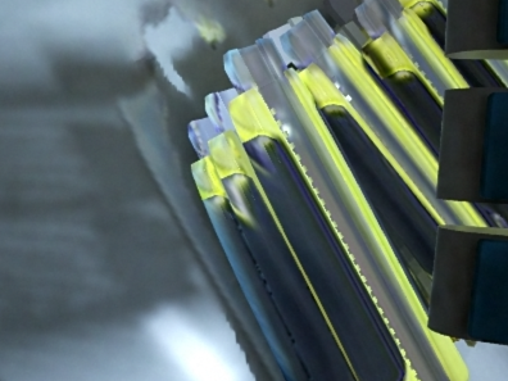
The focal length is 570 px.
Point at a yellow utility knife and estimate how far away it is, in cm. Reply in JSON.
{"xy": [326, 208], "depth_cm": 18.2}
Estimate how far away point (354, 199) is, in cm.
18.3
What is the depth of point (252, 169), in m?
0.184
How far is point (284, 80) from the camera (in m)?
0.179
